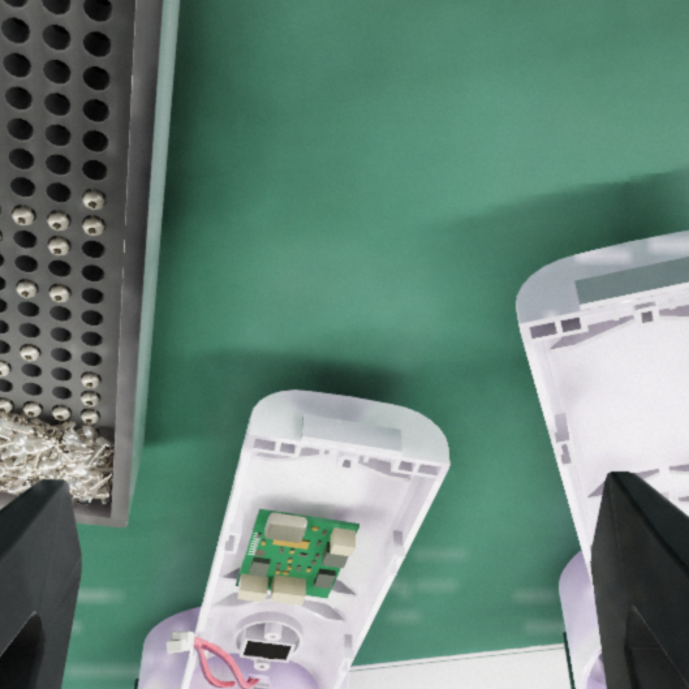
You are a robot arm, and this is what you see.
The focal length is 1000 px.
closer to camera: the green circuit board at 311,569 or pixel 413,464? Looking at the green circuit board at 311,569 and pixel 413,464, the camera sits closer to pixel 413,464.
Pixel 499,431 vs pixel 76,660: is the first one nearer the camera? Yes
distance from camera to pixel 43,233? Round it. In this image, the depth of pixel 43,233 is roughly 17 centimetres.
